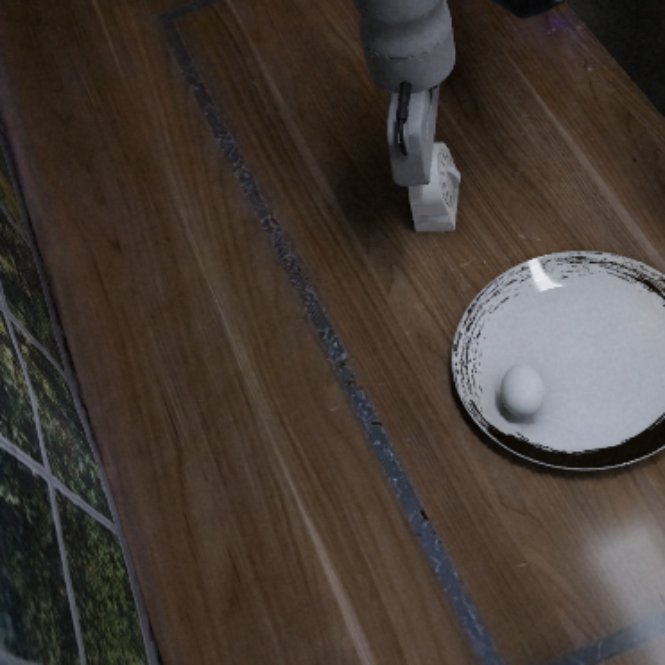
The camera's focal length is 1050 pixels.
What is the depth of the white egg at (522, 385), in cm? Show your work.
Actual size: about 5.3 cm
Edge pixels: (522, 364), (522, 417)
Size in the image = 417 - 364 = 53 px
Distance = focal length * actual size / size in the image = 1050 * 5.3 / 53 = 105.0 cm
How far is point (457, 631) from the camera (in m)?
0.94
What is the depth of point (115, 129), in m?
1.36
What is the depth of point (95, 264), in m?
1.24
